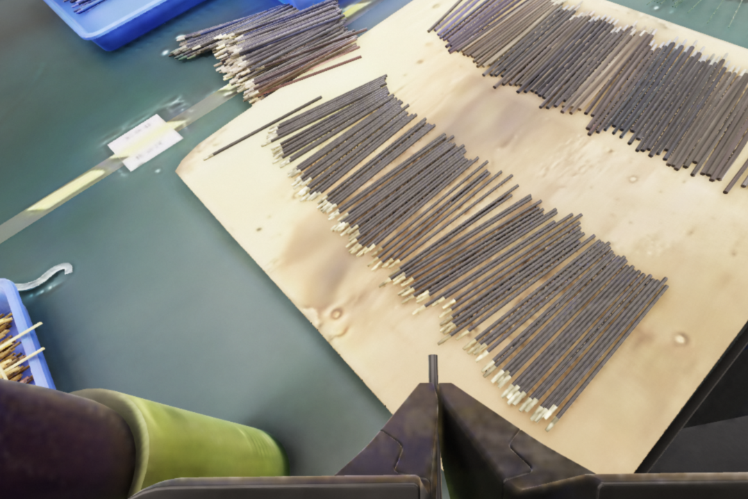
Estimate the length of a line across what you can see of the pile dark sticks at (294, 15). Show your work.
Actual span ~ 13.5 cm
Endpoints: (231, 36), (338, 2)
Span in the image = sqrt((338 - 231)**2 + (36 - 2)**2) = 112 px
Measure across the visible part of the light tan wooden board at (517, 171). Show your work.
Actual span ~ 42.5 cm
Endpoints: (356, 49), (735, 336)
Span in the image = sqrt((735 - 356)**2 + (336 - 49)**2) = 475 px
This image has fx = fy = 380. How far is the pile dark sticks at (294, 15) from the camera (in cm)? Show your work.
Distance from the camera = focal length * actual span / span in the image = 380 * 13.5 / 112 = 45.8 cm
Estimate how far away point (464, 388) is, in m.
0.25
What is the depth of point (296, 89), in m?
0.40
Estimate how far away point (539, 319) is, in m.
0.26
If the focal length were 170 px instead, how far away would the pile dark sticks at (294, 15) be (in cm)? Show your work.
Distance from the camera = focal length * actual span / span in the image = 170 * 13.5 / 112 = 20.5 cm
